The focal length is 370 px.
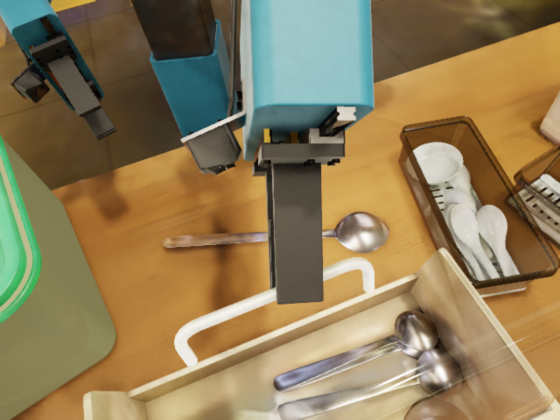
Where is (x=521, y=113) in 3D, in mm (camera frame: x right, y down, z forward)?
(423, -169, 638)

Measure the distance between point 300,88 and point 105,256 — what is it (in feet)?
1.690

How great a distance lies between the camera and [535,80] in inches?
26.79

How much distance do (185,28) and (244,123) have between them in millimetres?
596

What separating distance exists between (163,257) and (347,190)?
11.89 inches

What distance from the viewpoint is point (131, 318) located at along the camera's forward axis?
49.6 centimetres

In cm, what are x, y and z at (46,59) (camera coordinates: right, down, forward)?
(-24.5, -15.8, 38.4)

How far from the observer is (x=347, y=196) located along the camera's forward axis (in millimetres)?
574

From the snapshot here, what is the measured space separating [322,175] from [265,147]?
451 millimetres

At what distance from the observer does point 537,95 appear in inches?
25.90

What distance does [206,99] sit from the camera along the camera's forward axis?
83.0 centimetres

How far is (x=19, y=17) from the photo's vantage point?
0.355 m

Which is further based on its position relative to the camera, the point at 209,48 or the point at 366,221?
the point at 209,48

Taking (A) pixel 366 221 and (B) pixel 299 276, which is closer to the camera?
(B) pixel 299 276

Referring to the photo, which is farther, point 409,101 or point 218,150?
point 409,101

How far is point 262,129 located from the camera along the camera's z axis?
0.167m

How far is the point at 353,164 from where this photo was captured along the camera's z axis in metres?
0.608
